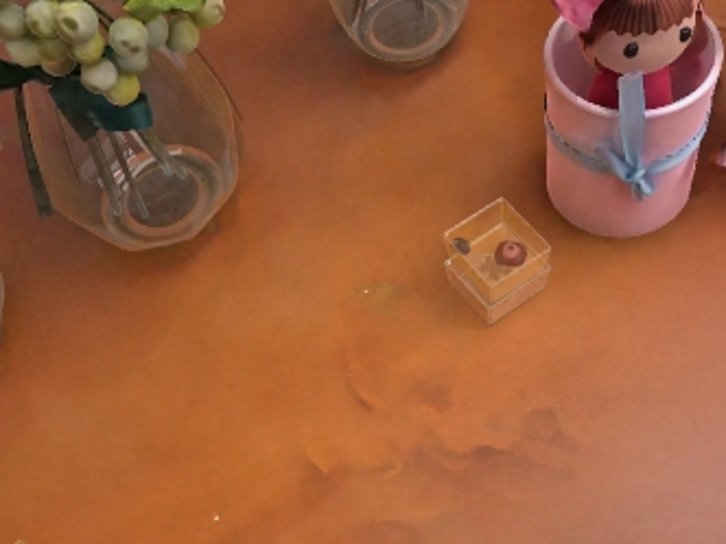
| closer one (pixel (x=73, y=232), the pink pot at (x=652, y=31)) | pink pot at (x=652, y=31) |
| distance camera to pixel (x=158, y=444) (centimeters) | 40.3 |
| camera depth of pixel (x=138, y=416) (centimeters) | 41.1 |
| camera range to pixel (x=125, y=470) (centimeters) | 39.9 |
